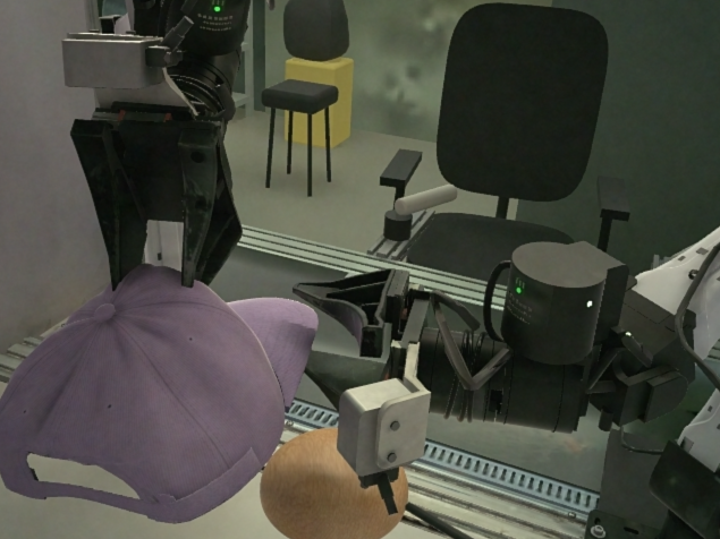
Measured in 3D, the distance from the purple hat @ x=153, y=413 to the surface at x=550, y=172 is 76.1 inches.
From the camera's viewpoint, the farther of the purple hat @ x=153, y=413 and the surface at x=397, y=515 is the surface at x=397, y=515.
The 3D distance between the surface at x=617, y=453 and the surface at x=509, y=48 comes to 58.9 inches.
